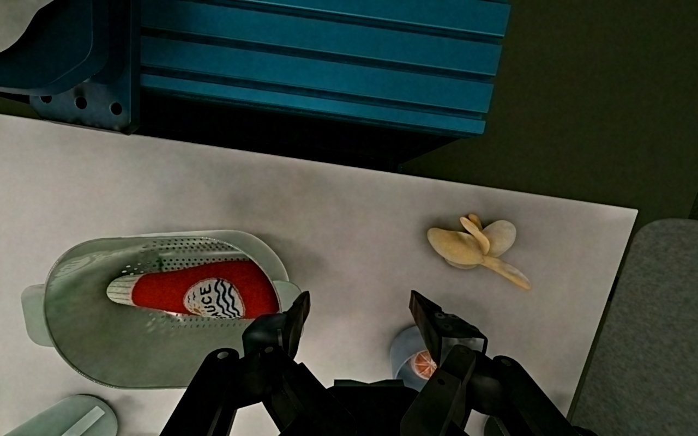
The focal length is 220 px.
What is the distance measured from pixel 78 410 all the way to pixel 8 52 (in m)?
0.484

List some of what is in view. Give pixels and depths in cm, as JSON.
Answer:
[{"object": "peeled banana", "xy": [467, 250], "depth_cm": 27.9}]

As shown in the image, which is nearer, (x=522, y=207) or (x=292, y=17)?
(x=292, y=17)

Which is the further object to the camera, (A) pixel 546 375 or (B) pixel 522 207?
(A) pixel 546 375

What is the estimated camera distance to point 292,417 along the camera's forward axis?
0.297ft

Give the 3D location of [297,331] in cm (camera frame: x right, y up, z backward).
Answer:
(-3.4, -7.4, -14.6)

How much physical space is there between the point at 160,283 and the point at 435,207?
373mm

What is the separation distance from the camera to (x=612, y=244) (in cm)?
31.6

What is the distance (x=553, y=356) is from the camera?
34.4 cm

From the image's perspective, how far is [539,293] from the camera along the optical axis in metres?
0.329

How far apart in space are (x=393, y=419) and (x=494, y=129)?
3.338 feet

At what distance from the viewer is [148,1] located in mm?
281

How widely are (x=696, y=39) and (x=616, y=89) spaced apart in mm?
295

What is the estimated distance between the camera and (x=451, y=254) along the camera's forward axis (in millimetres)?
284

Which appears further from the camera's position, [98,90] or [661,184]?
[661,184]

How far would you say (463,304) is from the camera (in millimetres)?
334

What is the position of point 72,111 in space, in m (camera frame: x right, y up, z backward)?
(-0.364, 0.140, -0.292)

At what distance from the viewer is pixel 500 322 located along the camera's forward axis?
0.337 metres
